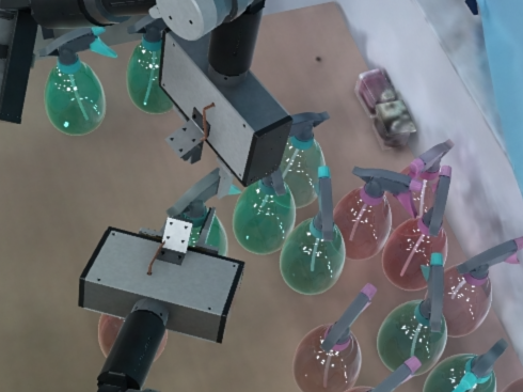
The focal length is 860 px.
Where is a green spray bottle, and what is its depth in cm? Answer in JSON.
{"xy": [70, 114], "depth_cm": 121.1}
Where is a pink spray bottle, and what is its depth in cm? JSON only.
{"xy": [352, 213], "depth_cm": 114.2}
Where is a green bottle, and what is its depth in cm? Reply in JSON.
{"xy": [306, 253], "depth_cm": 110.3}
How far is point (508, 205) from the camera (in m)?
1.110
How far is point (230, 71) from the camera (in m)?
0.785
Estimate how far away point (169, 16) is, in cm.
69.0
